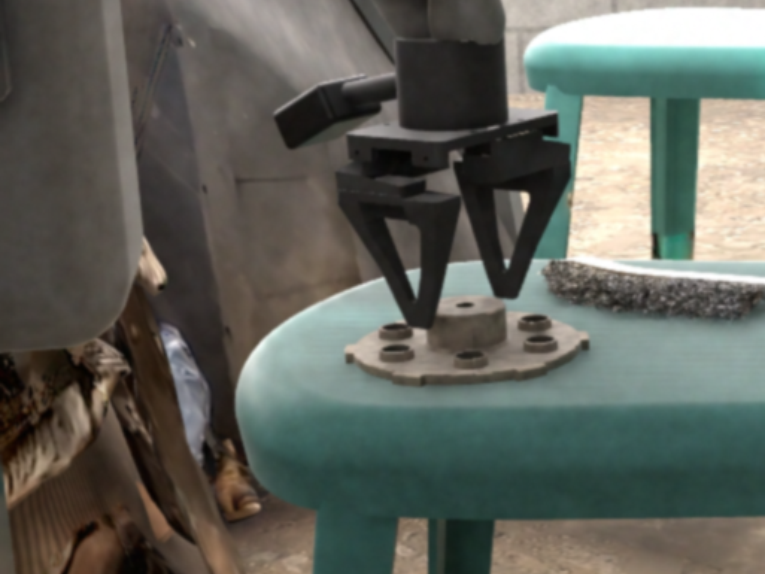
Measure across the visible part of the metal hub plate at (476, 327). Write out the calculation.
True size ~ 12.8 cm
Opposite edges: (346, 346), (587, 333)
Apparent size = sqrt((587 - 346)**2 + (346 - 333)**2) = 241 px
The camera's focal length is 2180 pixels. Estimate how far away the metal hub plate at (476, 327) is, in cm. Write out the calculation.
Depth = focal length * true size / apparent size = 2180 * 12.8 / 241 = 115.8 cm
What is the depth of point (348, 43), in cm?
257.5
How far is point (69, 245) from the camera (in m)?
0.63
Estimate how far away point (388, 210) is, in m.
1.10
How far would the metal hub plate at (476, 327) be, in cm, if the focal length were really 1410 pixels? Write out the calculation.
Depth = focal length * true size / apparent size = 1410 * 12.8 / 241 = 74.9 cm
